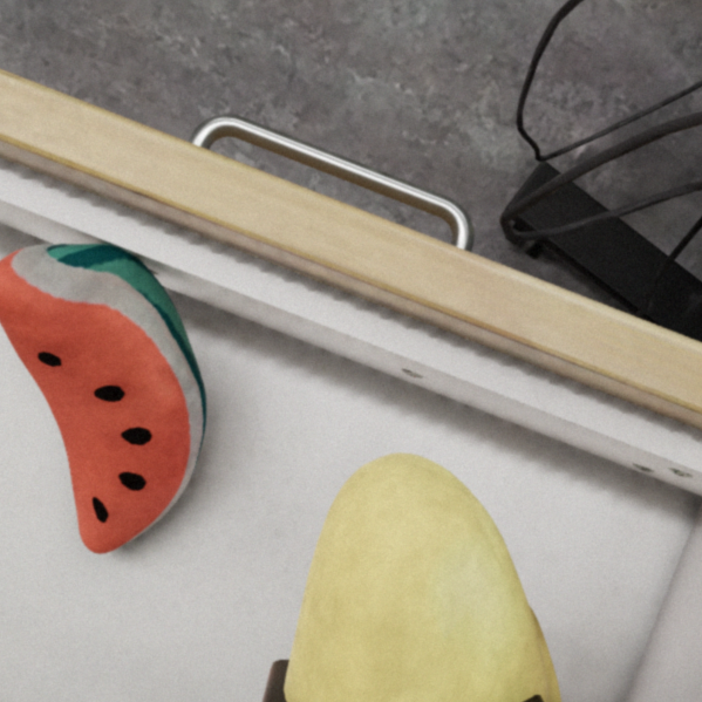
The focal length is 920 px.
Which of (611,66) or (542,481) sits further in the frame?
(611,66)

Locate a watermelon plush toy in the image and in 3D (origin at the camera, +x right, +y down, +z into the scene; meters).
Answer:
[77, 294], at (-0.084, -0.017, 0.287)

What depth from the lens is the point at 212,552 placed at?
1.235ft

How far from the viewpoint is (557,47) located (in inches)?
44.39

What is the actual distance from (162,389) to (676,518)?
0.22m

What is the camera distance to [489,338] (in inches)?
10.71

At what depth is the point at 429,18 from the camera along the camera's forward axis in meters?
1.13

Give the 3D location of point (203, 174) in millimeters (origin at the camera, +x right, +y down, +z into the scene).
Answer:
(-41, -49, 264)

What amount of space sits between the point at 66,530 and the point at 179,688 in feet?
0.27

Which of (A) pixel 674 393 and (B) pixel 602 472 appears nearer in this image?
(A) pixel 674 393

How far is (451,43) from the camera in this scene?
113.0 centimetres

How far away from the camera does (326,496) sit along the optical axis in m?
0.38

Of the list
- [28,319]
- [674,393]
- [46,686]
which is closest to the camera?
[674,393]

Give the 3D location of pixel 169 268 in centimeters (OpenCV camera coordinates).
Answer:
(-5.9, -2.6, 30.2)

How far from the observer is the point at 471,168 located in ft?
3.66

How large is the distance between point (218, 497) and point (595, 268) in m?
0.74

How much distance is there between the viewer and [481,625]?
131 mm

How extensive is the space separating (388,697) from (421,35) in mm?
1097
